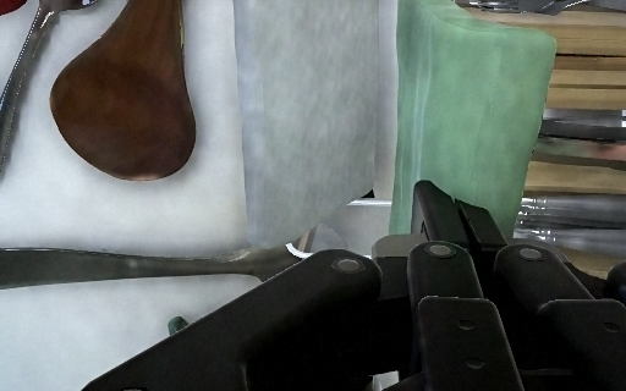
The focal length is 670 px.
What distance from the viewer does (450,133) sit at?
0.500ft

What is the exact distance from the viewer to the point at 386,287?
12.3 cm

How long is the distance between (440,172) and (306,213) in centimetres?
11.5

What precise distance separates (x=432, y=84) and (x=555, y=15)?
1.081ft

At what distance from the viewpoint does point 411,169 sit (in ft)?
0.642

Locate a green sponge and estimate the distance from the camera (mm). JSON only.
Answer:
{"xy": [486, 86], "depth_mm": 143}

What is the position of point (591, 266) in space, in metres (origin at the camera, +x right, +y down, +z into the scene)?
(0.206, 0.053, 0.499)

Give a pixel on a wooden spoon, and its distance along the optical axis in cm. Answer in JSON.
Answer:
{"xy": [114, 120], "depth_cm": 31.5}

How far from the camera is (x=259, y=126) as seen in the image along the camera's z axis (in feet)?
0.797

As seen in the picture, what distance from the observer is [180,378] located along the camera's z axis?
0.295 feet

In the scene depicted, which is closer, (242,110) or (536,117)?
(536,117)

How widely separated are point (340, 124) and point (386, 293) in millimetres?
160

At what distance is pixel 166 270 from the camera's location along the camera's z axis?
0.338 metres

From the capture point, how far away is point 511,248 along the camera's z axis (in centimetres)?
12.7

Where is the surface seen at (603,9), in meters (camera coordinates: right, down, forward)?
(0.200, -0.129, 0.465)

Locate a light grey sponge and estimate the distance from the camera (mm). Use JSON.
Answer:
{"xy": [280, 62], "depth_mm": 236}

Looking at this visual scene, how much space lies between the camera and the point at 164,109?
0.307m

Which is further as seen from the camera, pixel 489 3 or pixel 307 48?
pixel 489 3

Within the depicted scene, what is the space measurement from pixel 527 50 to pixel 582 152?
362 millimetres

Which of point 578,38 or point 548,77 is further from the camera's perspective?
point 578,38
